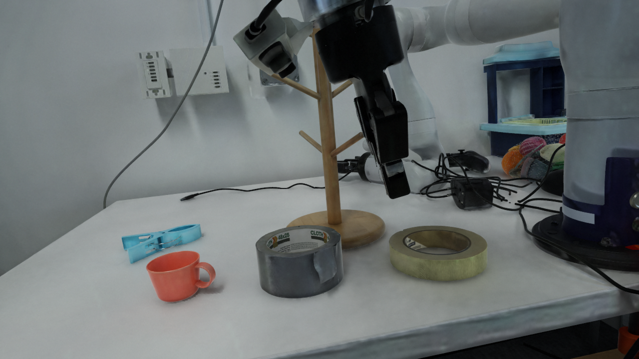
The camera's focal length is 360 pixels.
Q: From where the camera is, is the surface at (53, 351) the more distant one compared to the surface at (28, 303)?
[A] Yes
[B] No
A: B
Q: Camera distance of the tangled thin cables at (445, 157)?
[A] 72.9 cm
[B] 47.1 cm
[C] 113.0 cm
A: A
Q: how far apart the black game controller at (480, 162) and the surface at (436, 288)
[A] 178.7 cm
[B] 103.5 cm
[C] 308.6 cm
[D] 59.9 cm
A: D
